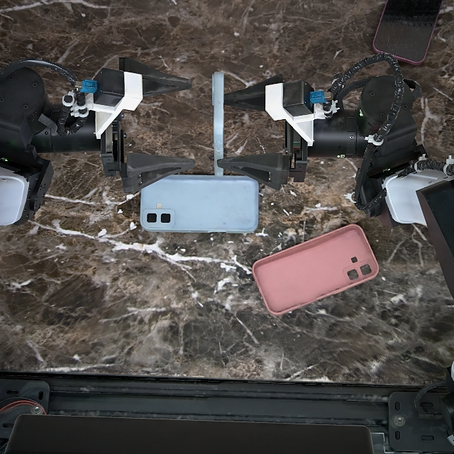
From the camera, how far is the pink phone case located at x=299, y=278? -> 4.9 feet
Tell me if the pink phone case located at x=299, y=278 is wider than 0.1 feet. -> yes
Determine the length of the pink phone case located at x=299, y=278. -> 0.5 feet
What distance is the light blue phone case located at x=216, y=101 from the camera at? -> 4.2 feet
